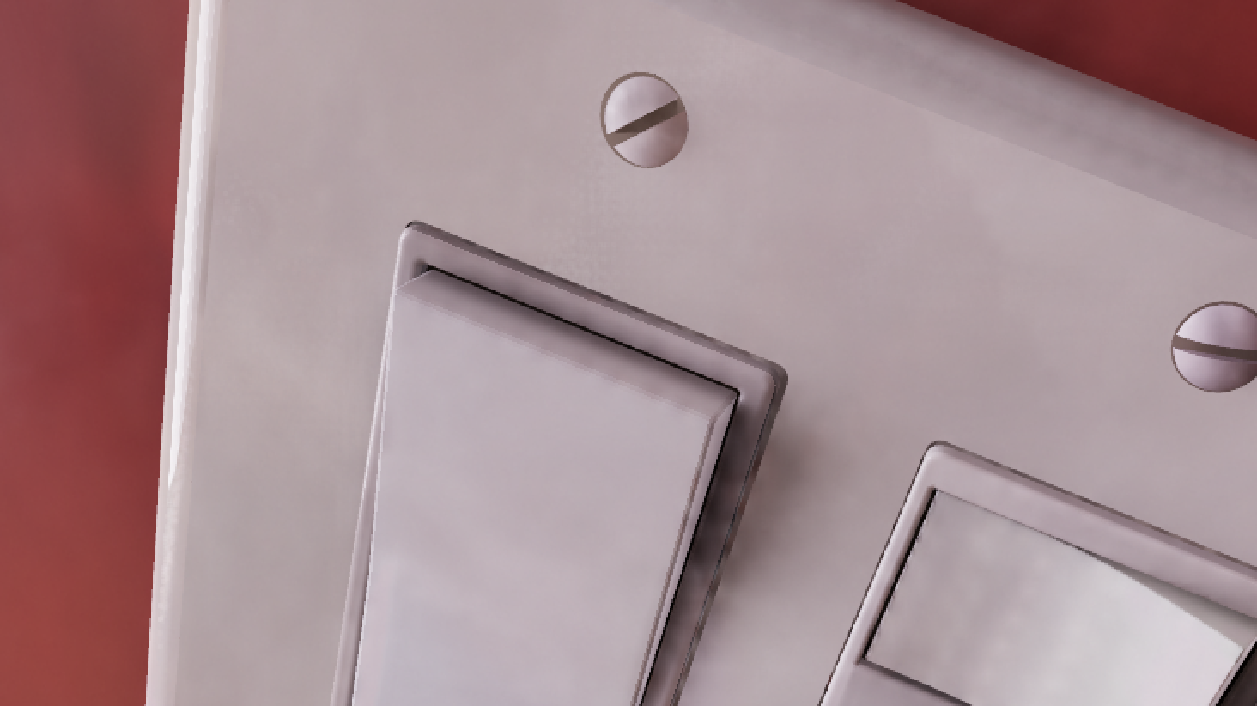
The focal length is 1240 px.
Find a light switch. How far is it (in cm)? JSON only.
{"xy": [467, 617], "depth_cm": 11.4}
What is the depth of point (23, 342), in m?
0.125
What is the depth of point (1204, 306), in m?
0.088
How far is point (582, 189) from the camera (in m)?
0.095
